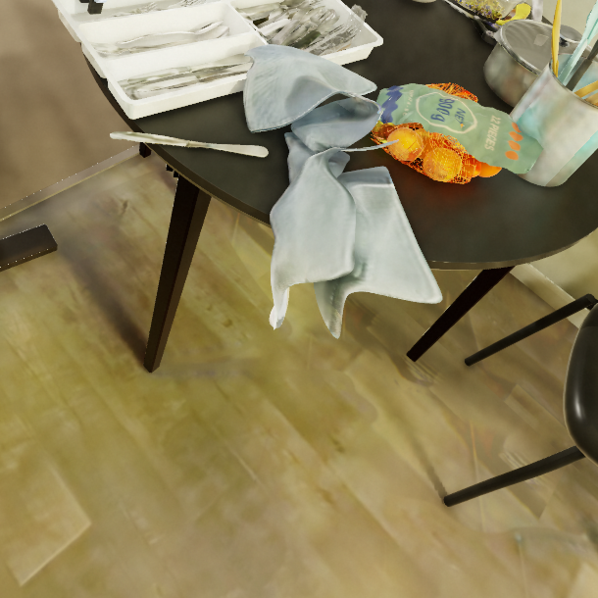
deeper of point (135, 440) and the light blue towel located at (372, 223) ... point (135, 440)
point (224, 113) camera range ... 78.7 centimeters
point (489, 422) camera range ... 155.3 centimeters
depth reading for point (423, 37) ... 106.4 centimeters
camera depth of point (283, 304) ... 77.8 centimeters
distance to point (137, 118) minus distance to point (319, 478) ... -62.0 centimeters
